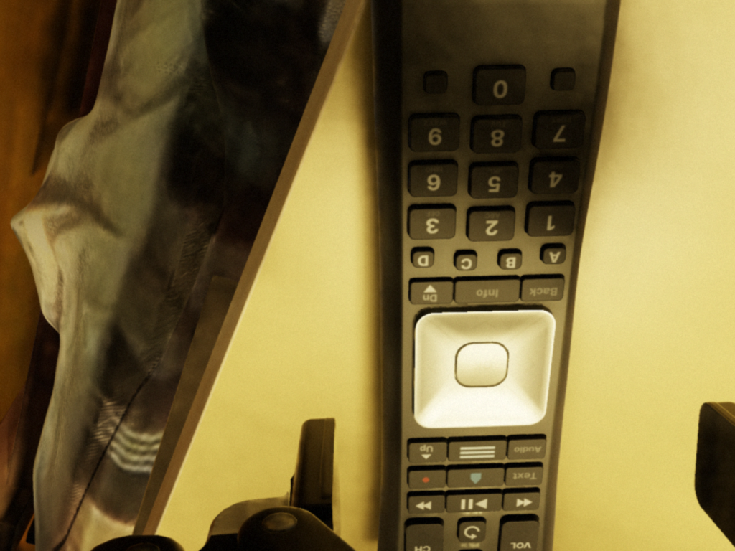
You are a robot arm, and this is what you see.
which farther the surface at (x=355, y=222) vs the surface at (x=637, y=531): The surface at (x=637, y=531).
proximity winner the surface at (x=564, y=463) vs the surface at (x=520, y=125): The surface at (x=520, y=125).
3D dist the surface at (x=564, y=463) to the surface at (x=677, y=440): 34 mm.
the surface at (x=64, y=440) compared to the surface at (x=12, y=511), nearer: The surface at (x=64, y=440).
